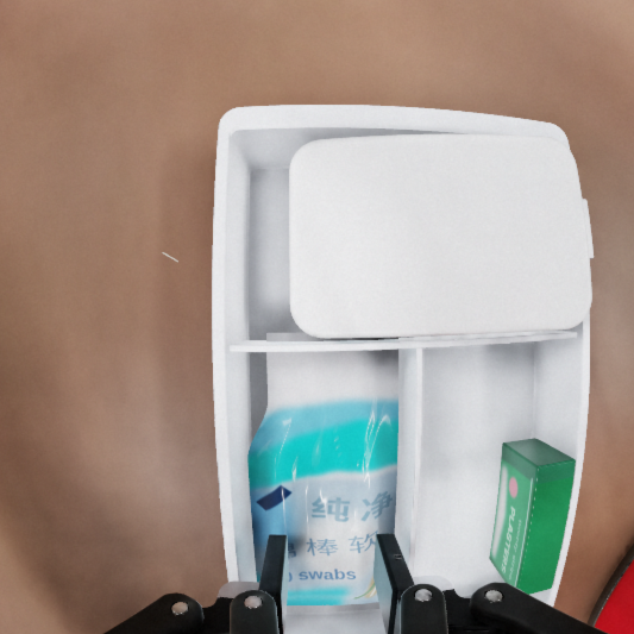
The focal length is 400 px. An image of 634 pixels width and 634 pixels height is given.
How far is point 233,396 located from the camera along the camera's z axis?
0.459 ft

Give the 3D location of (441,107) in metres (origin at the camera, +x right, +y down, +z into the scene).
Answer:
(0.061, -0.100, 0.170)

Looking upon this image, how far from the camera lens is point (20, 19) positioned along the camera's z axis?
0.545 ft

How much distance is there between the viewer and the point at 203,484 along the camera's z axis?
0.545 feet

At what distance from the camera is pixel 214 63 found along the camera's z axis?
168 millimetres

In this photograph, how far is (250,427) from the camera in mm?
164

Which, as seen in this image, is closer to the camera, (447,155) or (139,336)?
(447,155)

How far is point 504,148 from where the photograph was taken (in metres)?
0.127

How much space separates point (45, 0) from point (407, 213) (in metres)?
0.279

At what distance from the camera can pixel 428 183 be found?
0.132 m

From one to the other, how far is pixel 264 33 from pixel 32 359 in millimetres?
202

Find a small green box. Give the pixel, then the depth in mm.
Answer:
[531,545], 130 mm

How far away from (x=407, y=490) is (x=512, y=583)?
0.071 meters

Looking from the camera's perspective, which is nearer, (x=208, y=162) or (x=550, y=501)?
(x=550, y=501)

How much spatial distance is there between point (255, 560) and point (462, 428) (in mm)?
108

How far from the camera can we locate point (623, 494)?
0.170 m

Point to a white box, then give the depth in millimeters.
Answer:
[503,231], 128 millimeters

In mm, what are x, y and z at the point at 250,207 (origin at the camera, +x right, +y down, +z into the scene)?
(-28, -46, 166)
